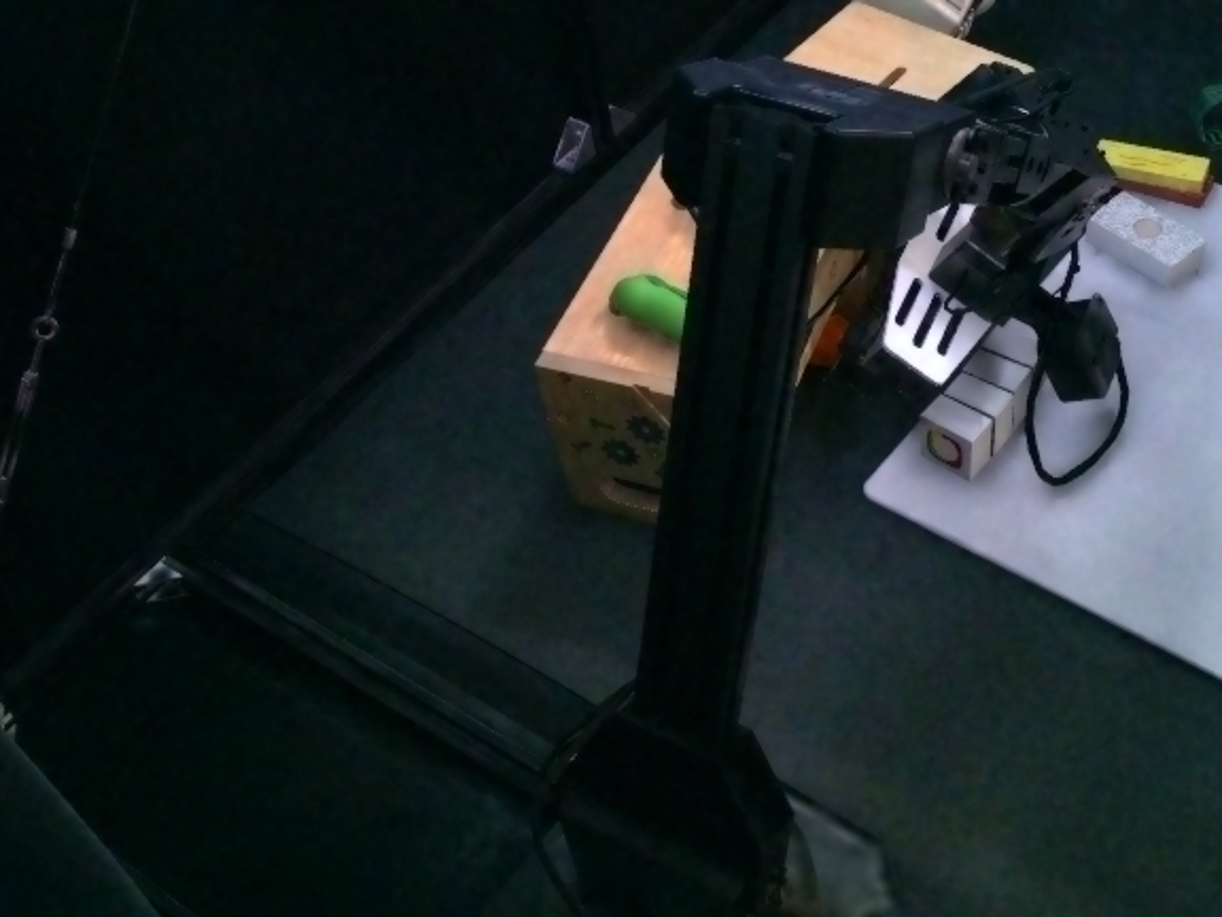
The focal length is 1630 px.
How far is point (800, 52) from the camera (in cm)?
110.3
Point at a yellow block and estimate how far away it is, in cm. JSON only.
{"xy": [1161, 164], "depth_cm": 111.1}
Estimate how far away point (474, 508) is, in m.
1.015
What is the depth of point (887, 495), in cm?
97.8
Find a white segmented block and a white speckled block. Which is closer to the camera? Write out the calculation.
White segmented block: pixel (966, 440), depth: about 95.1 cm
White speckled block: pixel (1142, 240), depth: about 106.6 cm
Comparison: 95.1 < 106.6
Answer: white segmented block
